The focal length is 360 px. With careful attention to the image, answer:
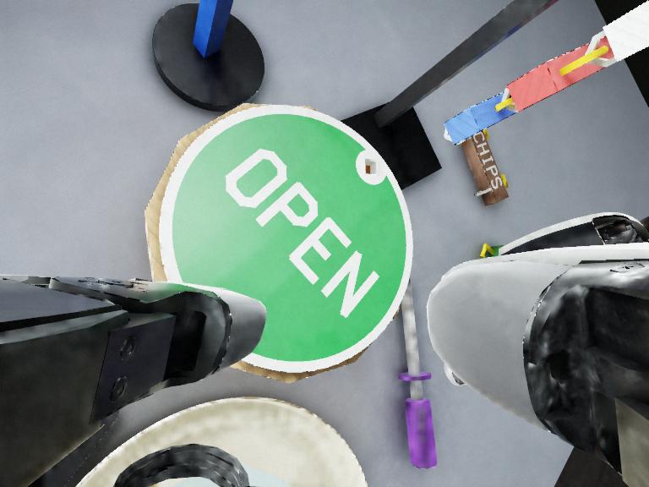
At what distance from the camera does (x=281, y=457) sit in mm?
243

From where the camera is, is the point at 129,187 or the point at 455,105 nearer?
the point at 129,187

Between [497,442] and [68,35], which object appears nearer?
[68,35]

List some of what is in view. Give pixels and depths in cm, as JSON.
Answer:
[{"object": "brown slat", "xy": [477, 147], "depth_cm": 35.3}, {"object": "purple-handled rod", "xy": [422, 456], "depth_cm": 26.7}, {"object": "sign", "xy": [259, 213], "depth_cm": 17.8}, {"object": "blue slat", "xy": [463, 128], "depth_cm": 20.6}]

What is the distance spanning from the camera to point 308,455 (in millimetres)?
251

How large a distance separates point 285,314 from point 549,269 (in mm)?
131

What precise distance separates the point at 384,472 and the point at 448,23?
0.43 metres

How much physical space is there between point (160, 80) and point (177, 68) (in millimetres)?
15

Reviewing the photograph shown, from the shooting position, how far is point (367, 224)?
0.669ft

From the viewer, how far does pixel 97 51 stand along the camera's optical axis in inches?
9.13

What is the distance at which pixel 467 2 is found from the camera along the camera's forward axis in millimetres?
400

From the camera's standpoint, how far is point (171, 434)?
0.22m

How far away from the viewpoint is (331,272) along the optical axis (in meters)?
0.19

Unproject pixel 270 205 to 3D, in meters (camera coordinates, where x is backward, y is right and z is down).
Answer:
(-0.181, -0.027, -0.019)

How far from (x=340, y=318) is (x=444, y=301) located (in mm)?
117

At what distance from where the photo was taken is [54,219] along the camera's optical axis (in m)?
0.21

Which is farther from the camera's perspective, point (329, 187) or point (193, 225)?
point (329, 187)

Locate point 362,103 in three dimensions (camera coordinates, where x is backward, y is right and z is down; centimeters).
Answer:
(-31.8, 3.4, -12.3)
